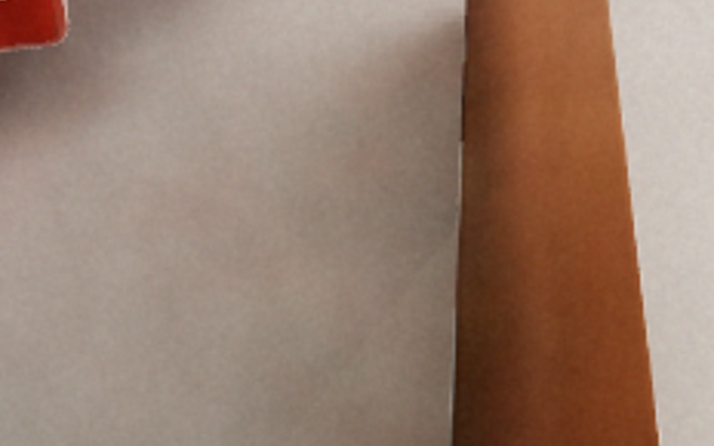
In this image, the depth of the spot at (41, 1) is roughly nineteen centimetres.
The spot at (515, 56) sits fourteen centimetres from the camera.
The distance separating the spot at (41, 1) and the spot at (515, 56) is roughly eight centimetres.
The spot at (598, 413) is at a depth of ten centimetres.
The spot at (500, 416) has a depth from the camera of ten centimetres.
